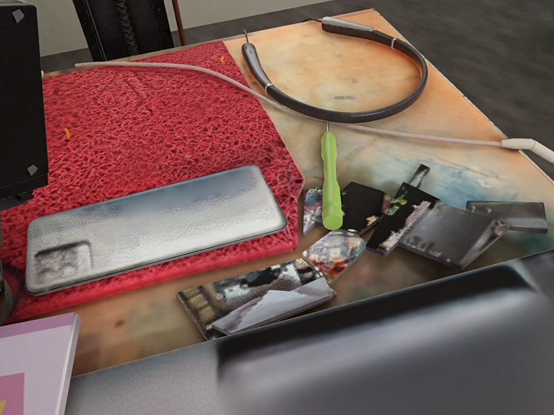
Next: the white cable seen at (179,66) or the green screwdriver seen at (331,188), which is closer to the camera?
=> green screwdriver
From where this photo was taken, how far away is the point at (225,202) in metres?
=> 0.382
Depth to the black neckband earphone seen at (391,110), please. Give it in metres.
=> 0.451
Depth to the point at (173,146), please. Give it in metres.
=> 0.439
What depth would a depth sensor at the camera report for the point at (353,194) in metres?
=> 0.387
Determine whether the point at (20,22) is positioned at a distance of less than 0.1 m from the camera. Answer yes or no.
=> no
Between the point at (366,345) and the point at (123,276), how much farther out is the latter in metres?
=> 0.073
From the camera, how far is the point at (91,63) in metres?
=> 0.546
